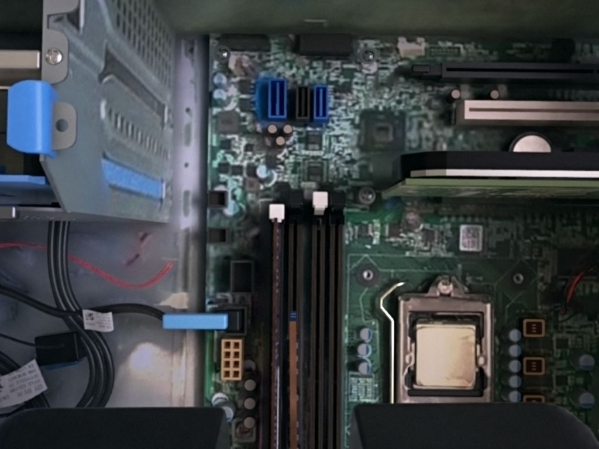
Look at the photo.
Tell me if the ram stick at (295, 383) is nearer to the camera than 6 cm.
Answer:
No
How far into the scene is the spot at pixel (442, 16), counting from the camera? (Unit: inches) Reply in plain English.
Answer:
From where the picture was taken, the spot at pixel (442, 16) is about 10.7 in away.
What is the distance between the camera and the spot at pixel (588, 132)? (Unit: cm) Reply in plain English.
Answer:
Looking through the camera, the spot at pixel (588, 132) is about 28.9 cm away.
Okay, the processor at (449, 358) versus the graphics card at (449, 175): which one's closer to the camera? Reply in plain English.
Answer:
In the comparison between the processor at (449, 358) and the graphics card at (449, 175), the closer to the camera is the graphics card.
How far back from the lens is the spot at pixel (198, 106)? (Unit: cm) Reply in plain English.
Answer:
The camera is separated from the spot at pixel (198, 106) by 29.7 cm.
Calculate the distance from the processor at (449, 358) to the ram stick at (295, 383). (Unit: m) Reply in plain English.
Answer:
Taking depth into account, the processor at (449, 358) and the ram stick at (295, 383) are 0.169 m apart.
